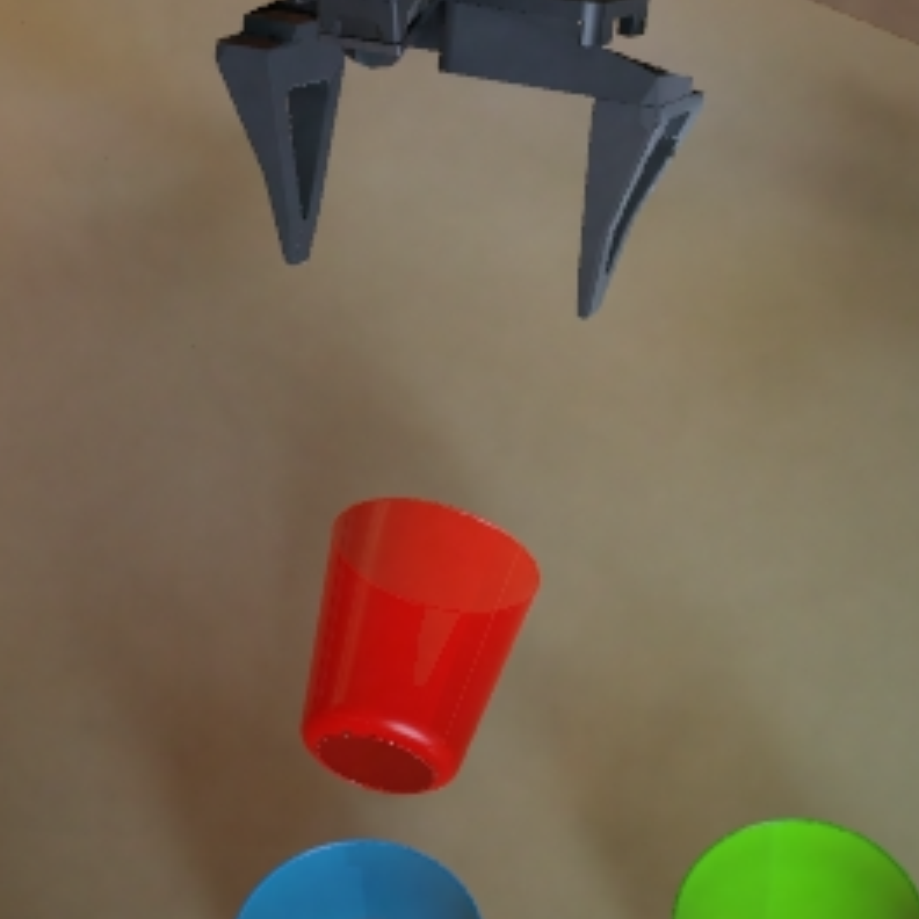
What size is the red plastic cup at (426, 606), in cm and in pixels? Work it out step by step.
Real size ≈ 10.2 cm
Opposite edges: (397, 793), (443, 504)
Size in pixels = √((443 - 397)² + (793 - 504)²) = 293 px
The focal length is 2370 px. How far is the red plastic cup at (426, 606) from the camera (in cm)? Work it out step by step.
Distance = focal length × real size / size in pixels = 2370 × 10.2 / 293 = 82.5 cm
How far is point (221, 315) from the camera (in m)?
0.974
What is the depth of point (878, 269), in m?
0.987
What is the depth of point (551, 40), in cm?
71.6
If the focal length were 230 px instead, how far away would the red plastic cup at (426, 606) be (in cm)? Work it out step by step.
Distance = focal length × real size / size in pixels = 230 × 10.2 / 293 = 8.0 cm
